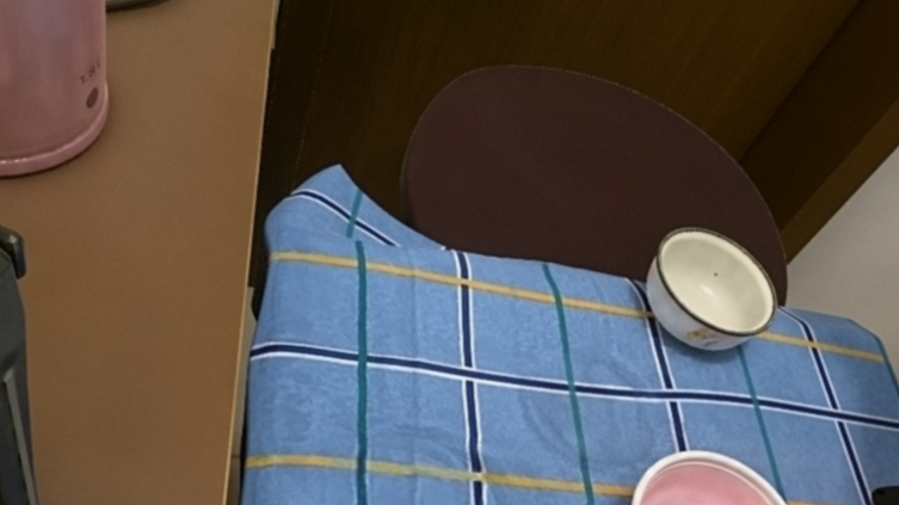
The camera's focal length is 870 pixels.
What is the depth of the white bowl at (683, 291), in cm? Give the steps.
True size ≈ 10.0 cm
Edges: (660, 243), (752, 335)
Size in pixels = √((752 - 660)² + (335 - 243)²) = 130 px
Distance = focal length · true size / size in pixels = 870 · 10.0 / 130 = 66.9 cm
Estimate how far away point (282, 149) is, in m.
1.290
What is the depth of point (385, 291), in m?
0.630
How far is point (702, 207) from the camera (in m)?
1.008
